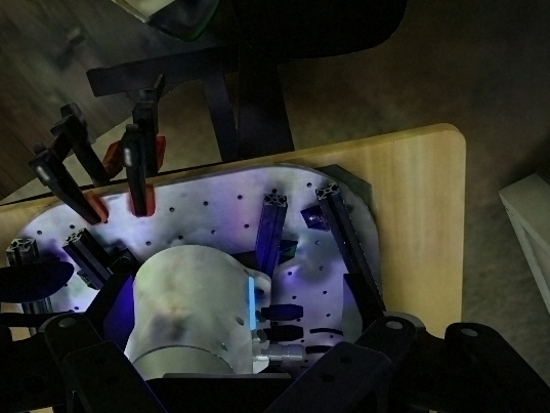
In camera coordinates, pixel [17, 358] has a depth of 0.128 m.
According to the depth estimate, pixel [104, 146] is 1.515 m from the camera.
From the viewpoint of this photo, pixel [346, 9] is 1.097 m away.
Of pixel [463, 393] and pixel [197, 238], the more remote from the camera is pixel [197, 238].
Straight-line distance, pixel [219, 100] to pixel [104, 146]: 0.418 m.
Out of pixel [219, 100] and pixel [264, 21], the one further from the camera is pixel [219, 100].
